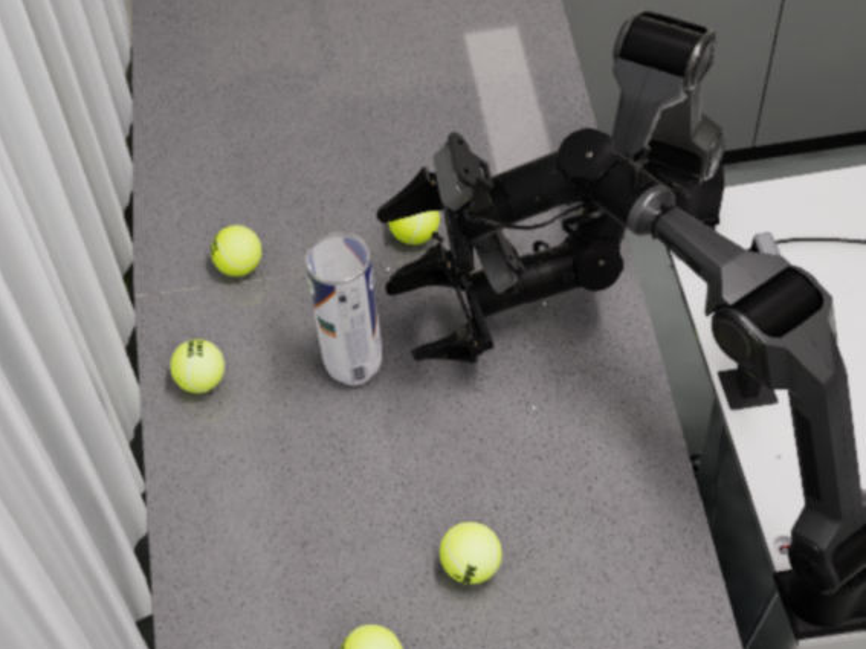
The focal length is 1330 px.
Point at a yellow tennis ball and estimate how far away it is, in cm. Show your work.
Location: (242, 246)
Edges: (235, 226), (235, 276)
Size in the image = 276 - 226 = 50 px
Actual size ≈ 6.5 cm
Distance = focal length × actual size / size in the image = 1330 × 6.5 / 50 = 172.9 cm
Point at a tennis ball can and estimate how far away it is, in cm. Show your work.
Location: (339, 326)
Edges: (314, 312), (377, 304)
Size in the image = √((377 - 314)² + (312 - 304)²) = 64 px
Actual size ≈ 7.3 cm
Distance = focal length × actual size / size in the image = 1330 × 7.3 / 64 = 151.7 cm
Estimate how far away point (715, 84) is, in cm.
264.1
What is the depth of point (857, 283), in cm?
175.3
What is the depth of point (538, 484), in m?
1.530
